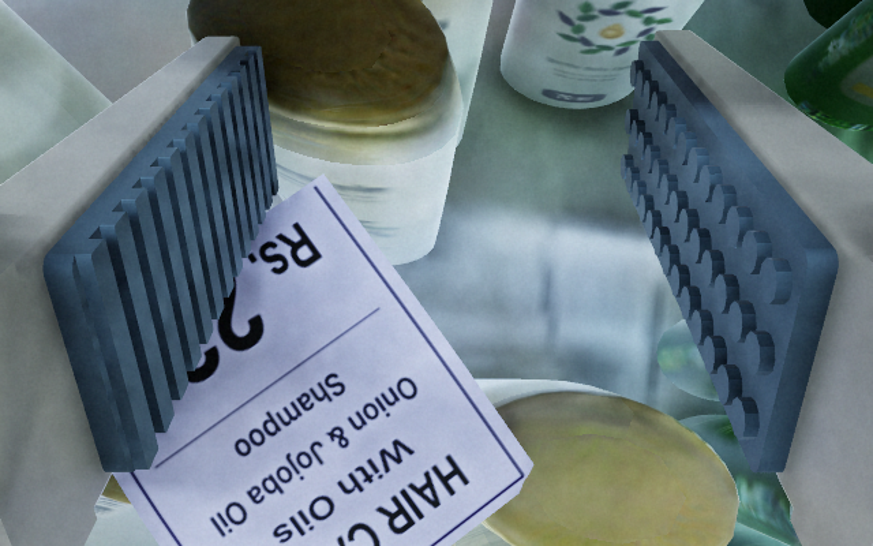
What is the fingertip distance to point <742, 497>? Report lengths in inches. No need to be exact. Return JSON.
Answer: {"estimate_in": 4}
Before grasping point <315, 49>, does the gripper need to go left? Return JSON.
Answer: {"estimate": true}
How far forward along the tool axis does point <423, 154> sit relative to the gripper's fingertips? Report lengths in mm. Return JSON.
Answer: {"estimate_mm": 17}
